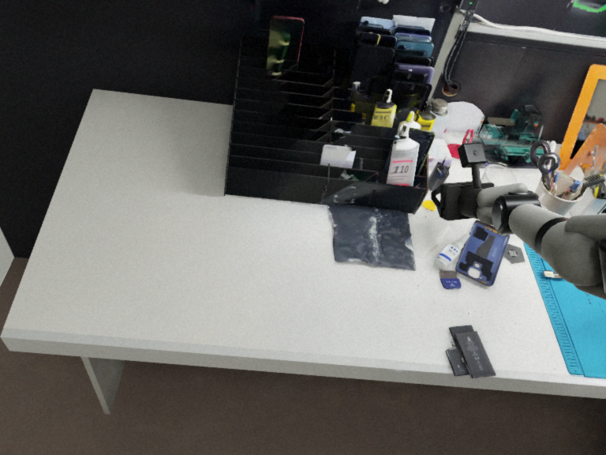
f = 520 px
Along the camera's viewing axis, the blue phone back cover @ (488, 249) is 108cm out.
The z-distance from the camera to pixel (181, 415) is 152cm.
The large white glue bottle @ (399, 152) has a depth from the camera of 100cm.
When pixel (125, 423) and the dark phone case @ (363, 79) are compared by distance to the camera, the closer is the dark phone case @ (363, 79).
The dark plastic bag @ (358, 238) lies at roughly 103cm from the camera.
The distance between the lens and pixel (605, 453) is 163cm.
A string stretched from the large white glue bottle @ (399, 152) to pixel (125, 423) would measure 111cm.
